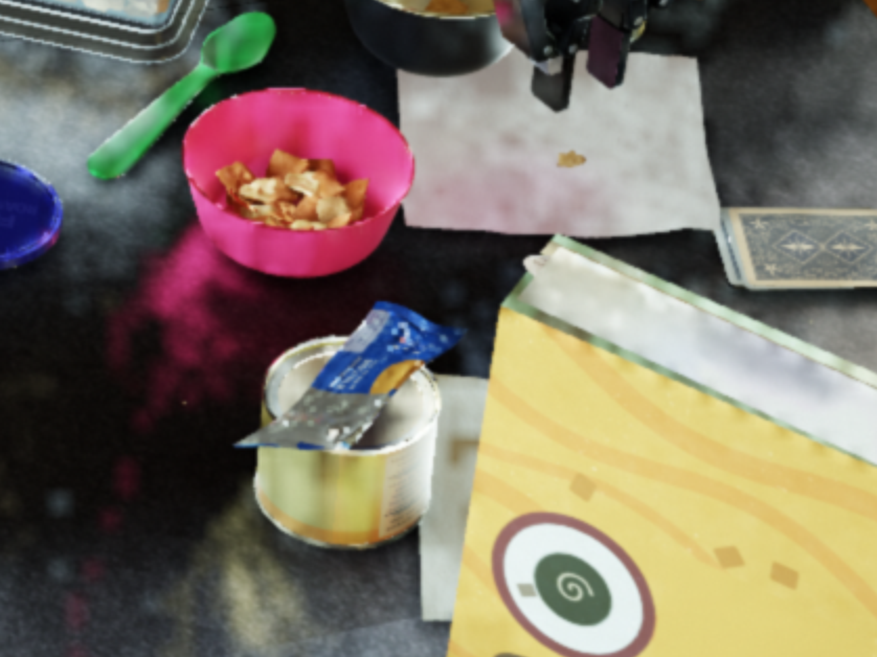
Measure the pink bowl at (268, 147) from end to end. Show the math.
True span ~ 11.8 cm
Endpoints: (188, 183), (412, 183)
Span in the image = 412 - 188 = 224 px
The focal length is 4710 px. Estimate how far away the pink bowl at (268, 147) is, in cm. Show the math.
Distance from the camera = focal length * true span / span in the image = 4710 * 11.8 / 224 = 248.1 cm
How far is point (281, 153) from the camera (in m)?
2.43
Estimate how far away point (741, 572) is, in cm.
192.1
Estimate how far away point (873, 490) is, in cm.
185.9
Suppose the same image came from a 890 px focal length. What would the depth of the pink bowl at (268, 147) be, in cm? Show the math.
Distance from the camera = focal length * true span / span in the image = 890 * 11.8 / 224 = 46.9 cm
